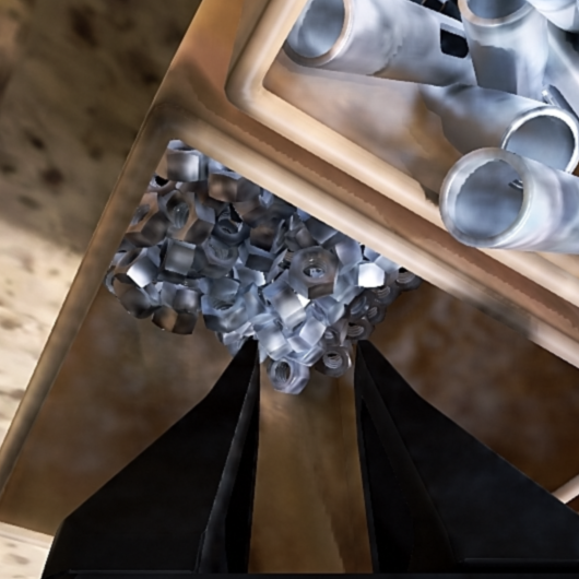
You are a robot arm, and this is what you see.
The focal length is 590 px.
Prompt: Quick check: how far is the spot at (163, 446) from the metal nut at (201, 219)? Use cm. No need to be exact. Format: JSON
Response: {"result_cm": 9}

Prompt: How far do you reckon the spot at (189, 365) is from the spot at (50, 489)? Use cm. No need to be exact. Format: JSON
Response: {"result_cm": 7}

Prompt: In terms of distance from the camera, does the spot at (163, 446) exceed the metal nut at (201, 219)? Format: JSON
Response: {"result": false}

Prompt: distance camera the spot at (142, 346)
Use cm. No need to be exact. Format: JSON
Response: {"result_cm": 20}

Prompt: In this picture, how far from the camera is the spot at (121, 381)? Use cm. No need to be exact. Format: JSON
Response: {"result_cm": 18}

